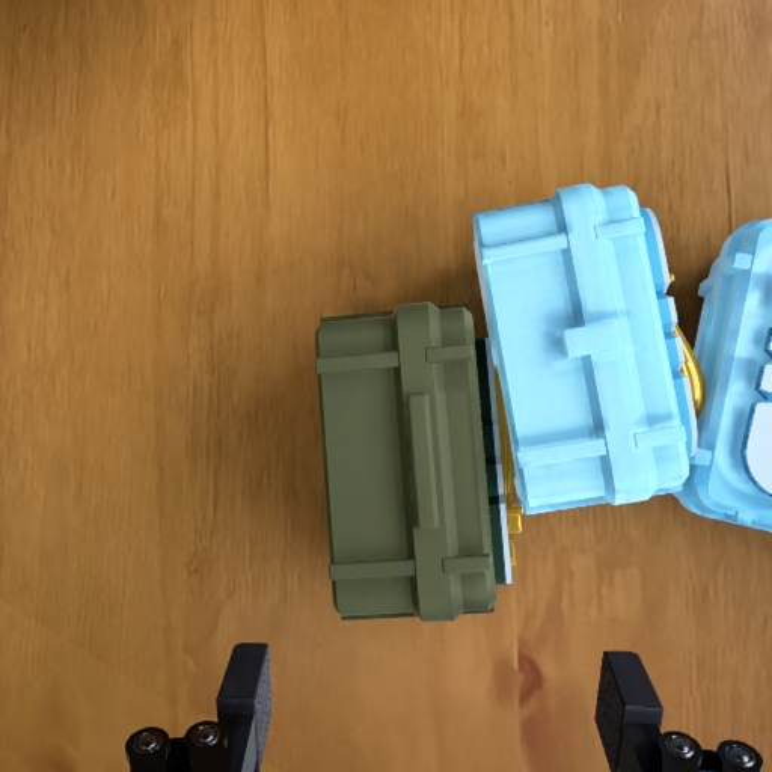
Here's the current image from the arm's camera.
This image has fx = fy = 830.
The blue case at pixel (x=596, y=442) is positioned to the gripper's right.
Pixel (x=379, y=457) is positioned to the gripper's left.
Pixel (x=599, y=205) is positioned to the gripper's right.
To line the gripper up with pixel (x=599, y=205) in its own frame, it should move 0.051 m right and 0.084 m up.
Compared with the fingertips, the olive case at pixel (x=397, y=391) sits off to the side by 0.008 m left.
